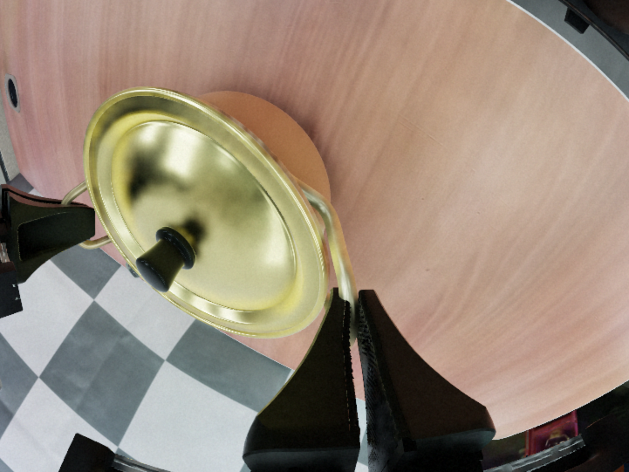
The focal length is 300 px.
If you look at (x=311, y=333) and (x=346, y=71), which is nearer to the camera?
(x=346, y=71)

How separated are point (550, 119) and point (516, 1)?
78.5cm

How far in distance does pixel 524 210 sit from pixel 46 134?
1.831 ft

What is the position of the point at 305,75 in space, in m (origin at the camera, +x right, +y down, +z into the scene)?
(-0.005, -0.093, 0.157)

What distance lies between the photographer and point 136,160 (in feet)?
0.425

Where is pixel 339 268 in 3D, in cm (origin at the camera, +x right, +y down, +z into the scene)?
(0.9, 1.2, 10.7)

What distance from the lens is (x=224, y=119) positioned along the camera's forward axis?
0.311 ft

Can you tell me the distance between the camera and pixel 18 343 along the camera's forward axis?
272 mm

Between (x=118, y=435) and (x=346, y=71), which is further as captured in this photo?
(x=118, y=435)

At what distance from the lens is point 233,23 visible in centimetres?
14.8

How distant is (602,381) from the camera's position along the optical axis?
208mm

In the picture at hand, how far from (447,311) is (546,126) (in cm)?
16.3

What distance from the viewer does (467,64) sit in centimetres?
12.2

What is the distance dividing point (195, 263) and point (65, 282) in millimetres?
394

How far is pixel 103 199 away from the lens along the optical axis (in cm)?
16.3

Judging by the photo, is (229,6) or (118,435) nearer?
(229,6)

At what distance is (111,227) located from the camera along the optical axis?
179 millimetres
